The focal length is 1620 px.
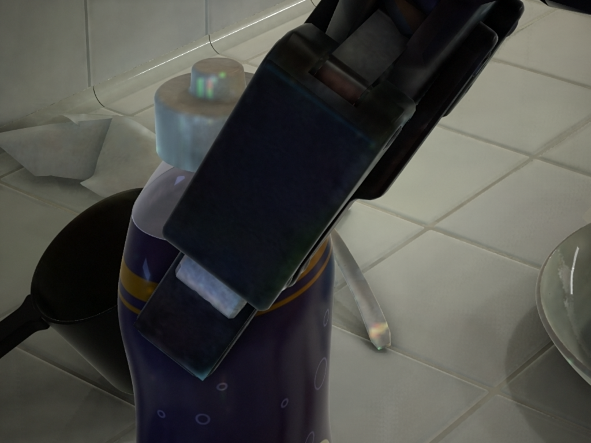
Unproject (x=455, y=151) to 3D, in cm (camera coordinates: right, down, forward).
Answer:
(9.5, -4.2, 97.1)

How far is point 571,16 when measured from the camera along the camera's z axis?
1.167m

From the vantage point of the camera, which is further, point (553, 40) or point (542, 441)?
point (553, 40)

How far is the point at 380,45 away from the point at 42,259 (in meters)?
0.453

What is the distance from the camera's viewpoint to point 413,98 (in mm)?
339

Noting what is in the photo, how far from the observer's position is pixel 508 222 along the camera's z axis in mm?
893

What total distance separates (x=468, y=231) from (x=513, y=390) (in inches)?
5.98

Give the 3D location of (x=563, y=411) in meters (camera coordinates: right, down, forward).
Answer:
(0.121, 0.086, 0.737)

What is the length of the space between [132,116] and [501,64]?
262mm

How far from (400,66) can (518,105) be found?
2.374ft

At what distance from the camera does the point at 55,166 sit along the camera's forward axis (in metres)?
0.924

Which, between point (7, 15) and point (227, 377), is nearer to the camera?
point (227, 377)

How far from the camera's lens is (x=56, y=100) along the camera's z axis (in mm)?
996

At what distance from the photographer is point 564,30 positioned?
3.749ft

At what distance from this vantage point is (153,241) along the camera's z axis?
1.246 feet

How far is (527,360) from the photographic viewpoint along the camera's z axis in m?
0.774

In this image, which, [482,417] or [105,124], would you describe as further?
[105,124]

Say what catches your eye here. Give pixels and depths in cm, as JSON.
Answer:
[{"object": "thin greyish-white strip", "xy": [374, 311], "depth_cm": 79.0}]
